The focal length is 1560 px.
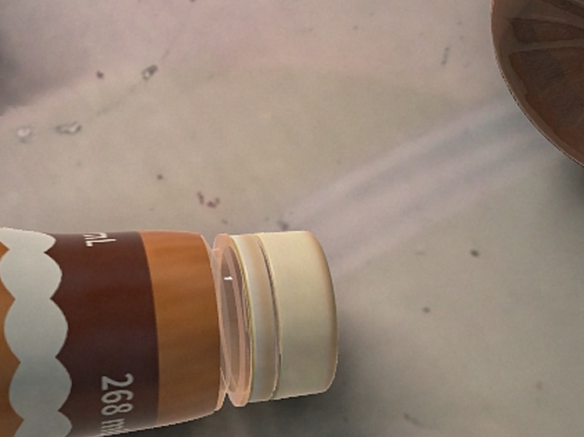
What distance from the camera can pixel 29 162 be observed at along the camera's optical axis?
12.38 inches

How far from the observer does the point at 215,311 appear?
0.26 meters

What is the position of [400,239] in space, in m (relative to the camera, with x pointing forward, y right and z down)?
(0.305, 0.021, 0.004)

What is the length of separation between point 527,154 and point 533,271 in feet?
0.09

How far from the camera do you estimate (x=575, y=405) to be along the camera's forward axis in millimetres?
287

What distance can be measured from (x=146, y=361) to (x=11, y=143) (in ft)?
0.26

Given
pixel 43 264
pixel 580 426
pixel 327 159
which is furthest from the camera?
pixel 327 159

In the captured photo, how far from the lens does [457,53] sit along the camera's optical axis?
1.073 ft

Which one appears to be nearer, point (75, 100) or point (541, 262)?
point (541, 262)

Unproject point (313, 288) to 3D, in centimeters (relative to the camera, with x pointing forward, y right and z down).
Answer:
(26.6, 0.4, 1.2)

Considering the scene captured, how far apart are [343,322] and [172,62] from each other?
0.07 meters

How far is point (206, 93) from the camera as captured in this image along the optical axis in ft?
1.06

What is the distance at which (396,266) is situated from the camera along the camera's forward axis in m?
0.30

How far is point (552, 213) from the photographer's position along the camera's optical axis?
30.7 centimetres

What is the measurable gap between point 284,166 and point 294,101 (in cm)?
1.6

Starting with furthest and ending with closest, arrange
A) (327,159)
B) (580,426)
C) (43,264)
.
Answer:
(327,159), (580,426), (43,264)

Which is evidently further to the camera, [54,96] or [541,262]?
[54,96]

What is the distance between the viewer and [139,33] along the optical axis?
1.084 ft

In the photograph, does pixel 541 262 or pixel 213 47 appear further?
pixel 213 47

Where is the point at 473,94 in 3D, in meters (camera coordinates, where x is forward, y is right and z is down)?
(0.322, 0.037, -0.025)

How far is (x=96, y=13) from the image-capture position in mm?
333

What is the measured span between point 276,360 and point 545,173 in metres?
0.08
